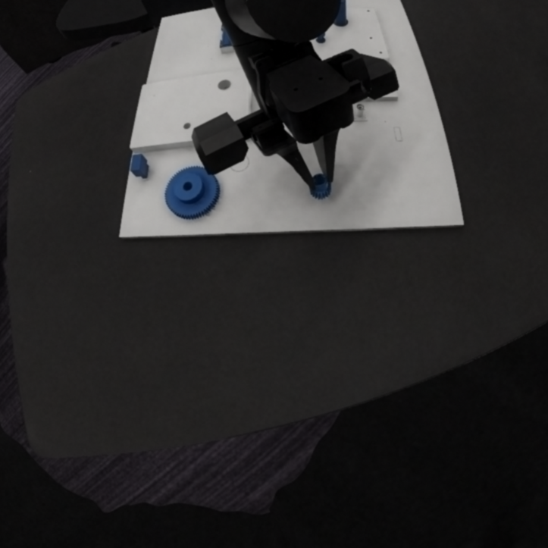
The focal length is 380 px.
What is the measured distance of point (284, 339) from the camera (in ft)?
1.23

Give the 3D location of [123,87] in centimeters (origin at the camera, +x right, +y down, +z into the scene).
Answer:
(-21.8, -27.2, 47.8)

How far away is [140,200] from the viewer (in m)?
0.42

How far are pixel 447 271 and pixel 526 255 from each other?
10.1cm

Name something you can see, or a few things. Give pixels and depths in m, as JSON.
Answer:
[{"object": "large blue gear", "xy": [192, 189], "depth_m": 0.391}]

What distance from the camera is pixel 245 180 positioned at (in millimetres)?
409

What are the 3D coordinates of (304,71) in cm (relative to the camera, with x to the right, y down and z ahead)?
(2.5, -14.4, 24.5)

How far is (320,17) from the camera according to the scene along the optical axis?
0.18m

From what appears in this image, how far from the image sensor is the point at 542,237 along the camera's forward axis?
0.36 meters

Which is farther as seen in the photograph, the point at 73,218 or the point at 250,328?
the point at 73,218

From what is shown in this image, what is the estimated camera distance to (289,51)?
0.25 m

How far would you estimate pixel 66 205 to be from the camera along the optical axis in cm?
44.2

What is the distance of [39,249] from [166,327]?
0.22 m

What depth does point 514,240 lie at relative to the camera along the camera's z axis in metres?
0.36

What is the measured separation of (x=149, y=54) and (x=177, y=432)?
0.52 meters

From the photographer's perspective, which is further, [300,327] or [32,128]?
[32,128]

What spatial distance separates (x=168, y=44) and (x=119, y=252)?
32.6 cm
